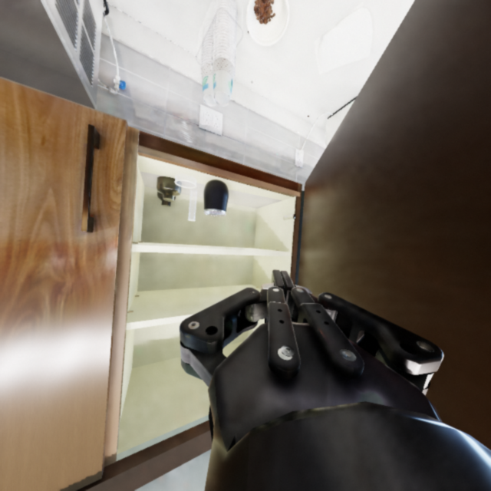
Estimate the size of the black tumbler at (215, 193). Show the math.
True size ~ 10.6 cm
Opposite edges: (215, 179), (215, 210)
Size in pixels = 210 - 179 = 31 px
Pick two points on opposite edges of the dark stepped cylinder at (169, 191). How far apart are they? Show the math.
True size ~ 8.3 cm
Opposite edges: (169, 177), (169, 201)
Size in pixels = 201 - 177 = 24 px
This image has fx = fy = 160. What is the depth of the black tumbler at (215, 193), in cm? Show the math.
Depth = focal length * true size / size in pixels = 160 * 10.6 / 31 = 54.7 cm
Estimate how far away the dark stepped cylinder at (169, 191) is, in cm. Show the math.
Depth = focal length * true size / size in pixels = 160 * 8.3 / 24 = 55.3 cm
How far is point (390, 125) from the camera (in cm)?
19.3
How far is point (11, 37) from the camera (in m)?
0.362
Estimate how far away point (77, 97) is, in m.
0.507
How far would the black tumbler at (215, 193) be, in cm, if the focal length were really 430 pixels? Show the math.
Depth = focal length * true size / size in pixels = 430 * 10.6 / 31 = 147.0 cm
